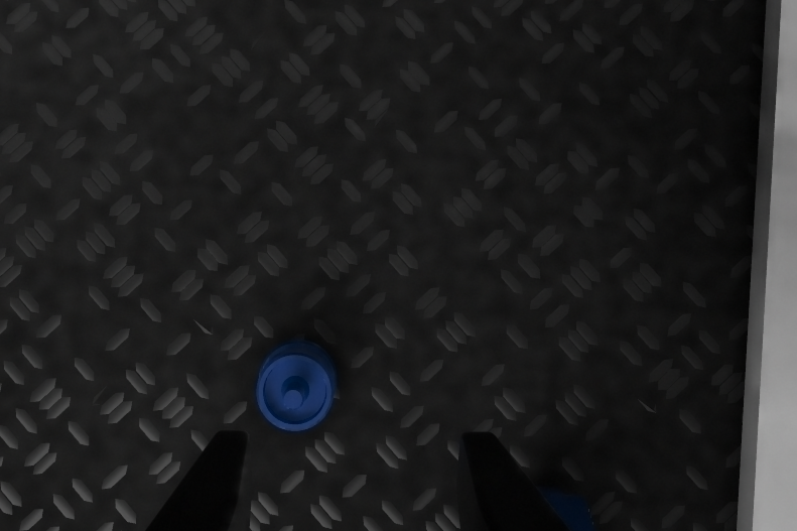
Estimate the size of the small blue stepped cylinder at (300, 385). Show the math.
Physical span ≈ 1.3 cm
Edges: (259, 377), (334, 392)
Apparent span = sqrt((334 - 259)^2 + (392 - 377)^2) = 76 px
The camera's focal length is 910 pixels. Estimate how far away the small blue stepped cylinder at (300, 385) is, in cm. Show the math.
Distance = focal length * physical span / apparent span = 910 * 1.3 / 76 = 15.6 cm
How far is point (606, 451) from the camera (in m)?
0.17
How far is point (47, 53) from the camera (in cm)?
17.8
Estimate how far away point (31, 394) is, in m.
0.17
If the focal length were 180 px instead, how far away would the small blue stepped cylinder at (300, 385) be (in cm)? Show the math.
Distance = focal length * physical span / apparent span = 180 * 1.3 / 76 = 3.1 cm
